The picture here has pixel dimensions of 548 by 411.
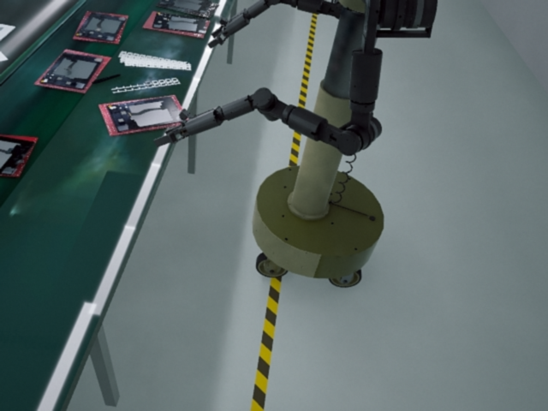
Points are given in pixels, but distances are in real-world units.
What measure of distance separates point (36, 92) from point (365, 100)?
125.9 centimetres

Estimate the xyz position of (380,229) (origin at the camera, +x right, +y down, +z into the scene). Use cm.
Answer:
(47.4, 10.5, 201.2)

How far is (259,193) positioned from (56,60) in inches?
39.42

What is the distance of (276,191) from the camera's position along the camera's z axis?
208.3 cm

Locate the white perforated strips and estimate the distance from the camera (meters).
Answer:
[143,64], 1.912 meters

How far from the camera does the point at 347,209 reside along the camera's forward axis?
2.068 m

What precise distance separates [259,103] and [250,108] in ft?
0.099

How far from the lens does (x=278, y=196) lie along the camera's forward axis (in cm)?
206.1

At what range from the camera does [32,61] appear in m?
1.829

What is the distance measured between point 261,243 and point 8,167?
1.023 m

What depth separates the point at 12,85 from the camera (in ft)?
5.573

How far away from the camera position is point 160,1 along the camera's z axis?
2358mm

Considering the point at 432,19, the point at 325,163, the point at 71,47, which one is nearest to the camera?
the point at 432,19

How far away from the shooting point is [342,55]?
1479 mm

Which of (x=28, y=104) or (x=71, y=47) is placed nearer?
(x=28, y=104)

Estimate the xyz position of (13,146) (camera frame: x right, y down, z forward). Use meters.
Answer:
(-0.841, -0.189, 1.460)

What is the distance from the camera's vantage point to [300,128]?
1.227m

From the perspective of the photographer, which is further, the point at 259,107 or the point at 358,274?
the point at 358,274
